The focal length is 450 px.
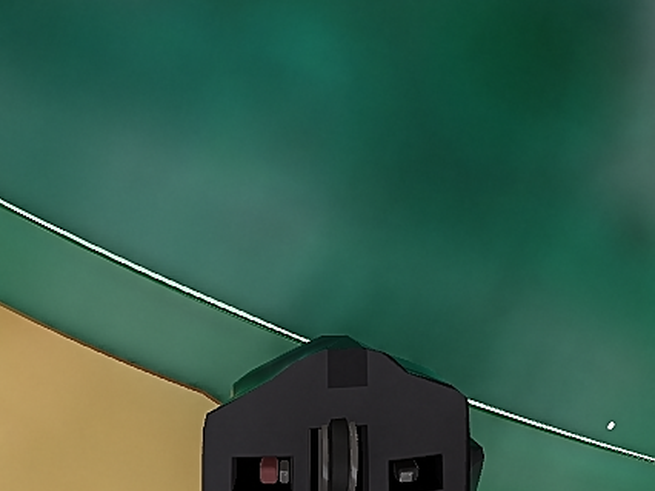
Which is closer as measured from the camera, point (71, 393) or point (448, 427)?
point (448, 427)

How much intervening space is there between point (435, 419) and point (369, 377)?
0.054ft

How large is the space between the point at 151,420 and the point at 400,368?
10.6 centimetres

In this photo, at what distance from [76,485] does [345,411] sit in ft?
0.467

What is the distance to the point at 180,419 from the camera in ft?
0.481

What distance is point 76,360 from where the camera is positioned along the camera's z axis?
0.143m

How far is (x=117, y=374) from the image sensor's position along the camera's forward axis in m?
0.144

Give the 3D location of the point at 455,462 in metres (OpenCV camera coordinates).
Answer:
(0.027, 0.044, 0.081)

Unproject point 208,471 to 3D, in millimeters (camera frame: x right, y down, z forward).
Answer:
(-22, 42, 74)

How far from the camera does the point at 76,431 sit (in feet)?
0.475

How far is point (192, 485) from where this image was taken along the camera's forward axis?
0.149 metres

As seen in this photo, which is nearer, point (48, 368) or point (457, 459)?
point (457, 459)

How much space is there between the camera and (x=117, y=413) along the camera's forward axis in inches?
5.71

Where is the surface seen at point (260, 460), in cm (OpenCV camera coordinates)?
(-1.3, 4.2, 8.0)

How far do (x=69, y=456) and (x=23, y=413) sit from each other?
0.026 m

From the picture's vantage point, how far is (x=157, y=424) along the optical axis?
0.480 ft

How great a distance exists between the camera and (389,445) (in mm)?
81

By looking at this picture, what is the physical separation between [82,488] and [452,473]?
6.05 inches

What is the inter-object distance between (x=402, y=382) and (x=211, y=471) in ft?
0.136

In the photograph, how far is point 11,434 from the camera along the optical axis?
0.143m
